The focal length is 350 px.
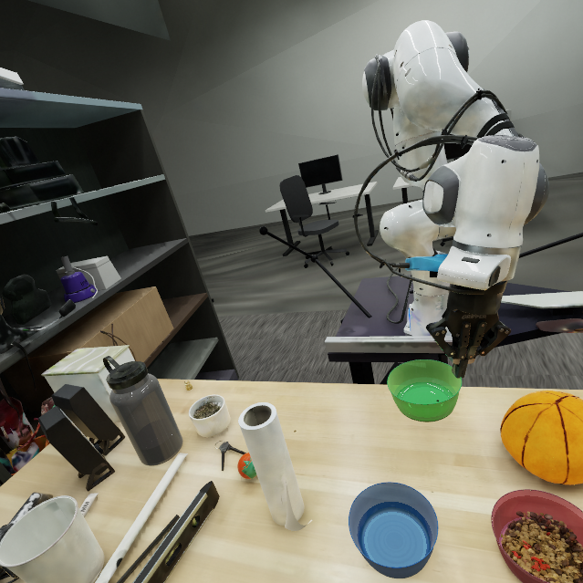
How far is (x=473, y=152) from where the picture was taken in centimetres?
45.6

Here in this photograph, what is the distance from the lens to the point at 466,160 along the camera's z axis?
0.475m

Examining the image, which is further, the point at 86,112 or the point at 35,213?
the point at 86,112

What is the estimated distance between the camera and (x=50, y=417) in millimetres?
665

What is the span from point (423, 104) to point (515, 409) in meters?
0.526

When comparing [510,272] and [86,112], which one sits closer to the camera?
[510,272]

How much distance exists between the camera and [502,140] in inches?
17.06

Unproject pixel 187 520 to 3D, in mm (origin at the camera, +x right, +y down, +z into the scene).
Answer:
(-161, 359, 536)

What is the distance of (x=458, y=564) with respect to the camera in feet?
1.410

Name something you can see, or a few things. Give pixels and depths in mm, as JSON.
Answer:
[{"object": "long dark block", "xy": [200, 508], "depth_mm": 562}, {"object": "pink bowl", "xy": [561, 512], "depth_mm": 433}, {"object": "green bowl", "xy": [417, 383], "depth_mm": 633}, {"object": "white tub", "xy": [57, 571], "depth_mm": 476}, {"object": "blue bowl", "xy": [398, 533], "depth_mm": 479}, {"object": "orange ball", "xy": [570, 439], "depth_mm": 458}]

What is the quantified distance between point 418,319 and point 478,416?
15.29 inches

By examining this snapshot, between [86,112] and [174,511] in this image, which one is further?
[86,112]

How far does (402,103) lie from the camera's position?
0.651 metres

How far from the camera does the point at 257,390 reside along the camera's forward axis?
0.877 metres

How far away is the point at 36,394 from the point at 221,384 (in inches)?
39.79

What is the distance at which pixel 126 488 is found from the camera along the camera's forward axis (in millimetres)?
677

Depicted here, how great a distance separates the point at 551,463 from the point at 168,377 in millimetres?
2084

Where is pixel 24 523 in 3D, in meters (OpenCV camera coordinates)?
(-0.397, 0.347, 0.521)
